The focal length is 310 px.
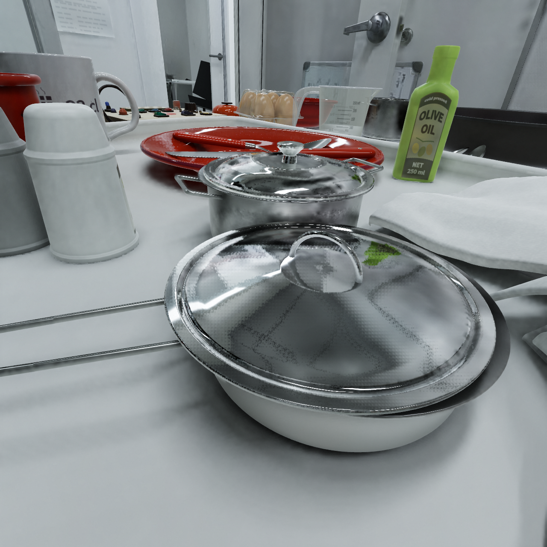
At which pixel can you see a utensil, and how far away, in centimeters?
(213, 140), 37.5 centimeters

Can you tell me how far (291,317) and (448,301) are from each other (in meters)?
0.049

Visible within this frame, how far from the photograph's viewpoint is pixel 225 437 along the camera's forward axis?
8.8 centimetres

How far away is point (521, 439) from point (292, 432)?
68 millimetres

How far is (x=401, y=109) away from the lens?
0.570 m

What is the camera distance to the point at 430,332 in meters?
0.080

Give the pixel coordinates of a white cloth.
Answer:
(519,226)

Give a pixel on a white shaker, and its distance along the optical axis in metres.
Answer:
(68,180), 0.144 metres

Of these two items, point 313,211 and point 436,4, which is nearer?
point 313,211

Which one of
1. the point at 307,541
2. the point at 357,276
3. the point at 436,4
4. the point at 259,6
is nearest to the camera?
the point at 307,541

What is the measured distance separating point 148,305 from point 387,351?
67mm

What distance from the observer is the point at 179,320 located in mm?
81

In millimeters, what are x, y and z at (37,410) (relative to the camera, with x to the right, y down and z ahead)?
(-69, 40, 92)

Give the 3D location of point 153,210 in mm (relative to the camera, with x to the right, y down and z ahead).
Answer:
(-87, -46, 229)

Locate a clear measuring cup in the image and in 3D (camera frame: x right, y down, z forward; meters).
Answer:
(349, 119), at (0.113, -0.230, 0.468)

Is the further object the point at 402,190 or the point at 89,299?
the point at 402,190

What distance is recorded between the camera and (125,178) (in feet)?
0.967

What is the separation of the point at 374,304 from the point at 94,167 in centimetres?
14.0

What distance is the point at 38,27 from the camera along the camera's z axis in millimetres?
1113

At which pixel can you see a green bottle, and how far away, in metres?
[424,124], 0.303 metres

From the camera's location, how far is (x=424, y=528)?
0.235 feet

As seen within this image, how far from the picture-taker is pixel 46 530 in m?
0.068
